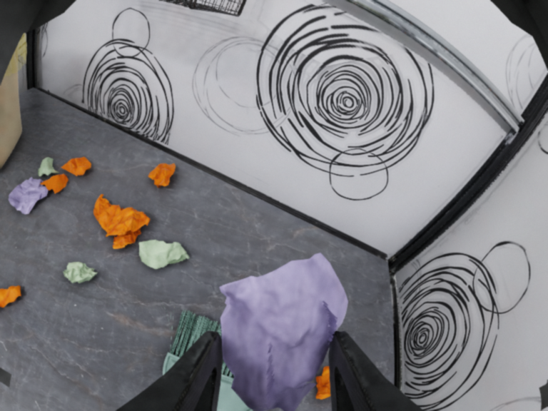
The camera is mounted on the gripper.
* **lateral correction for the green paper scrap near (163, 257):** left
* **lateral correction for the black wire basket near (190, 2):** left
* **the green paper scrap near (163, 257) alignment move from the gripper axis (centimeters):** 15.9 left and 9.6 down
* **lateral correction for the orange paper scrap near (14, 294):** left
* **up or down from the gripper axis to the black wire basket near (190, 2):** up
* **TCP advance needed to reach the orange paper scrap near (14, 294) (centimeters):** 5.0
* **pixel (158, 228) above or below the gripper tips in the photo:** above
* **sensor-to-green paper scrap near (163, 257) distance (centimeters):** 31.8
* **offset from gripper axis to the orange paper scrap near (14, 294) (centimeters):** 32.2 left and 8.0 down
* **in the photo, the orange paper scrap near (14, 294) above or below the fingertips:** above
